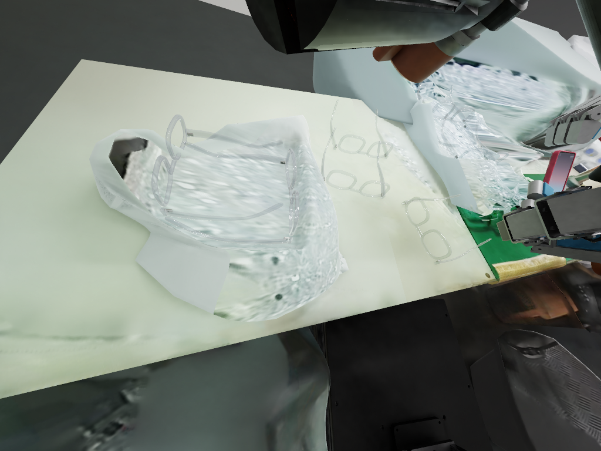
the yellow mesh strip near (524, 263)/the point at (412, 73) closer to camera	the point at (412, 73)
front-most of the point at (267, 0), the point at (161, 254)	the point at (267, 0)
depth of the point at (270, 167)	12.3 inches
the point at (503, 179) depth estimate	18.8 inches
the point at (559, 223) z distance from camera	6.9 inches
